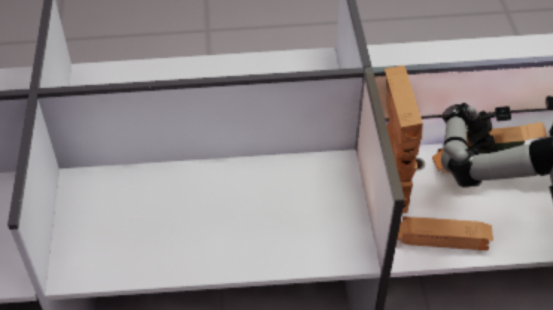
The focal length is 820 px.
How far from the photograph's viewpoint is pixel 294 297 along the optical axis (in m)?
3.23

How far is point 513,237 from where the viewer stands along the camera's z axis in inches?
98.95

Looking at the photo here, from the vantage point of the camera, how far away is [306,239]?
8.223ft

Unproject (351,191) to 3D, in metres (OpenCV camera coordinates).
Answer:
(0.239, 0.117, 2.634)

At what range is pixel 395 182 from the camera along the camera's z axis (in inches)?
86.95

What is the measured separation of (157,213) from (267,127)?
0.45 m

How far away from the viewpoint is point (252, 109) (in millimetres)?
2573

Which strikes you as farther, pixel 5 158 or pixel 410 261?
pixel 5 158

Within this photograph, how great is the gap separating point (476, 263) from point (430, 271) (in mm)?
140

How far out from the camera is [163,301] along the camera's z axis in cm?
320.8

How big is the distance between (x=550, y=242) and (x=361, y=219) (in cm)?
56.9

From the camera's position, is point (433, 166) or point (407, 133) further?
point (433, 166)

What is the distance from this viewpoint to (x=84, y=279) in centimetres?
240.4

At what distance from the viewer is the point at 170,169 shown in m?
2.70

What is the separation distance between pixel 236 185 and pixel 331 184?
309 millimetres

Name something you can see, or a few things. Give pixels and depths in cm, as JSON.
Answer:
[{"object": "stacked carton", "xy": [412, 133], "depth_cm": 235.3}]

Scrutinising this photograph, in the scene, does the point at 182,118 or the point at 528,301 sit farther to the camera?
the point at 528,301

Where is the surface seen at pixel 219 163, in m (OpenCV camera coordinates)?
(-0.189, 0.027, 2.714)
